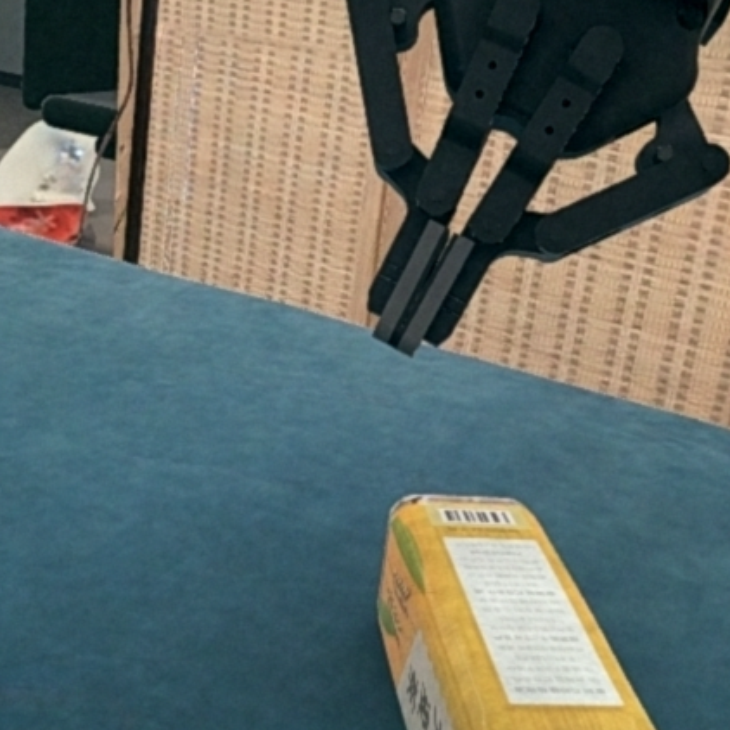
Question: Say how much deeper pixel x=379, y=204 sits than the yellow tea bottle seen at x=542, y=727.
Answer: 1.13 metres

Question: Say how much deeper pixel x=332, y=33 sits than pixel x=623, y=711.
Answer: 1.12 metres

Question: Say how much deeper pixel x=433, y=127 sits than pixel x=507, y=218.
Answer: 1.04 metres

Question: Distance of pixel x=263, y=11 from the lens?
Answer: 1.52 metres

